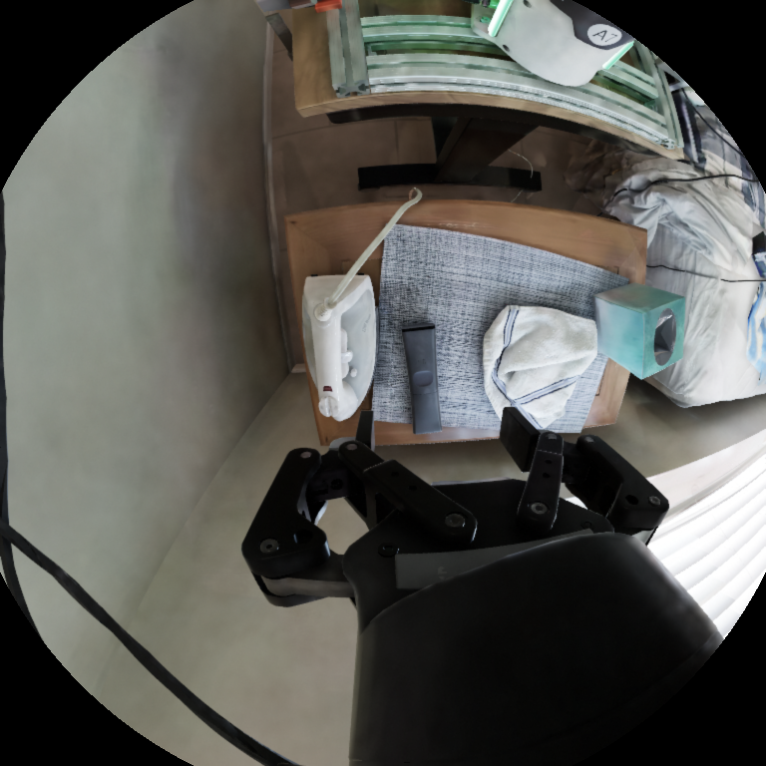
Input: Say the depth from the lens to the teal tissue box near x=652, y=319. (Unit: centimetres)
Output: About 28.5 centimetres from the camera.
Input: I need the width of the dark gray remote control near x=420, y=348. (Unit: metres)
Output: Roughly 0.048 metres.
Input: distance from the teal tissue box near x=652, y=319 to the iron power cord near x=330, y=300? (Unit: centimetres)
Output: It's about 43.3 centimetres.
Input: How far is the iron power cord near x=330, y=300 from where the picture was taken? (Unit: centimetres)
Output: It's 28.0 centimetres away.
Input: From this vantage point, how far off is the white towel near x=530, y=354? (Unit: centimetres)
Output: I'd estimate 43.1 centimetres.
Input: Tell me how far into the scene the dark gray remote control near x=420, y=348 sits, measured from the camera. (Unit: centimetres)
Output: Looks like 43.5 centimetres.
